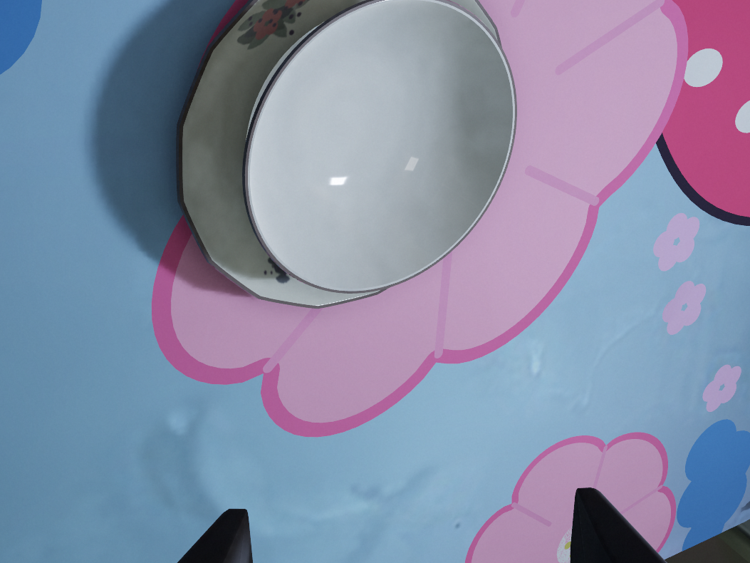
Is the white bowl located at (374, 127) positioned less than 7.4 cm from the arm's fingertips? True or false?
false
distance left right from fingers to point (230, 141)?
left: 5.5 cm
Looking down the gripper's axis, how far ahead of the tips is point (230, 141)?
about 15.9 cm
